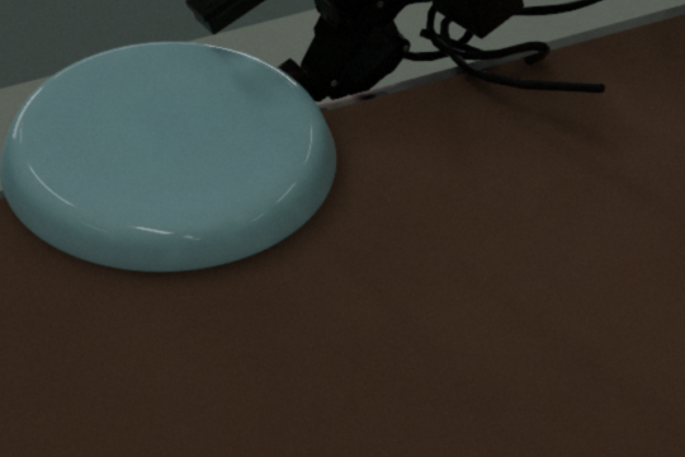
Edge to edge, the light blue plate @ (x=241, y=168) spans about 178mm.
